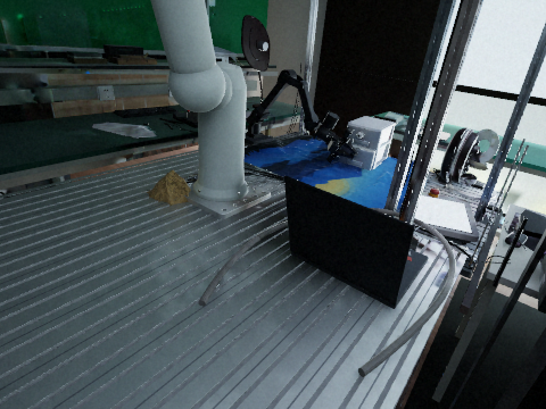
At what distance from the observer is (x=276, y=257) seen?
2.599ft

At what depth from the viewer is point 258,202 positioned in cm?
103.8

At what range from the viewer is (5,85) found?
1714mm

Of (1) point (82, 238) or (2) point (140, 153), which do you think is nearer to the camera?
(1) point (82, 238)

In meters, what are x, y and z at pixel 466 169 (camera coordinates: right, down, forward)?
(0.875, -0.155, 1.449)

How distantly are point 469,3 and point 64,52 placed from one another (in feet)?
6.50

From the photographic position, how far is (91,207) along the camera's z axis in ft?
3.06

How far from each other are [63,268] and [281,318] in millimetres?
461

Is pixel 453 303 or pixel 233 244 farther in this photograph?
pixel 453 303

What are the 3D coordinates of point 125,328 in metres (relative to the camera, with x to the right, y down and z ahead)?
(-0.250, 0.213, 0.582)

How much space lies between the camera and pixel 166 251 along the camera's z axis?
30.79 inches

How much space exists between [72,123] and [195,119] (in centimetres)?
63.2

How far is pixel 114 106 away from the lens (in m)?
2.15

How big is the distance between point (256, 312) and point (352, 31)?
299.2 cm

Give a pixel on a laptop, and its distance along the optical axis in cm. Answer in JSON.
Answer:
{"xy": [382, 275], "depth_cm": 62.5}

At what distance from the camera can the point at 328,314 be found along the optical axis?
2.103ft

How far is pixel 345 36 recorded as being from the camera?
2993 mm

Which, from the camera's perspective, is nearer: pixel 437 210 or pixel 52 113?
pixel 437 210
